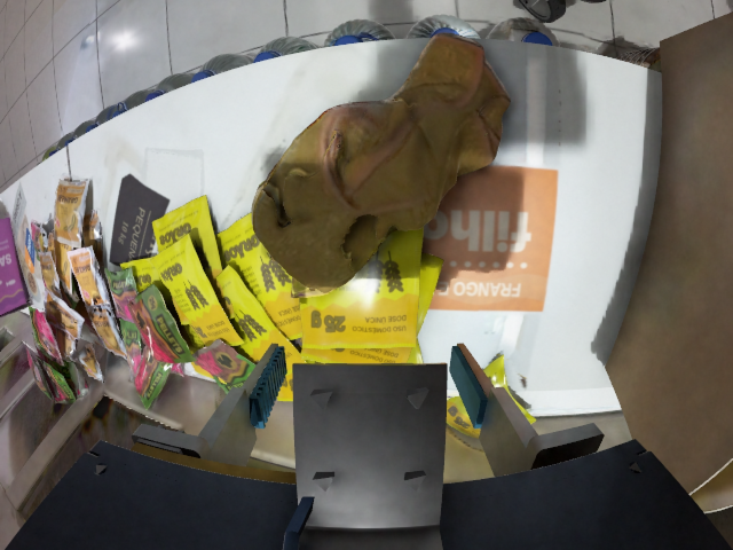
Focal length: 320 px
<question>Determine the distance from pixel (341,235) to pixel (100,300). Measure in metres. Answer in a sentence.</question>
<answer>It's about 0.344 m.</answer>
<question>Who is nearer to the camera, the yellow packet at pixel (195,304) or pixel (100,300)? Answer in a sentence.</question>
<answer>The yellow packet at pixel (195,304) sits closer.</answer>
<question>Based on this photo, what's the distance between the yellow packet at pixel (195,304) and the brown cloth at pixel (362,149) (metres)? Tell me briefly.</question>
<answer>About 0.192 m, straight-line.</answer>
<question>Measure how far pixel (473,204) and pixel (320,25) are from each other. Measure in metres. Tell me briefly.</question>
<answer>Estimated: 0.819 m.</answer>
<question>Which has the larger distance to the camera, pixel (557,500) or the brown cloth at pixel (362,149)? Answer in a sentence.</question>
<answer>The farther one is the brown cloth at pixel (362,149).</answer>
<question>What is the distance between the camera and pixel (408,277) (metres)? Tell me briefly.</question>
<answer>0.205 m.</answer>
